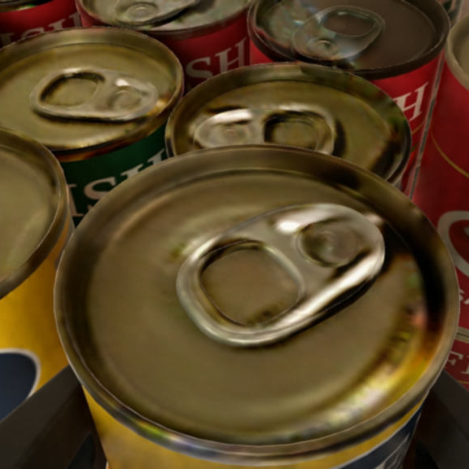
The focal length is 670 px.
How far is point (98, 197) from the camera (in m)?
0.152
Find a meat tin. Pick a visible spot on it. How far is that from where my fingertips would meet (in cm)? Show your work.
Where the fingertips would meet: at (253, 374), depth: about 11.7 cm
Meat tin: at (271, 304), depth: about 8.9 cm
Ahead = object depth - fingertip depth = 8.9 - 11.7 = -2.8 cm
Right of the fingertips: about 0.1 cm
Down from the fingertips: about -1.5 cm
Total distance = sqrt(ahead^2 + right^2 + down^2) = sqrt((-2.8)^2 + 0.1^2 + (-1.5)^2) = 3.2 cm
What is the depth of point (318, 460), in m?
0.074
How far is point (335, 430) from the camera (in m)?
0.076
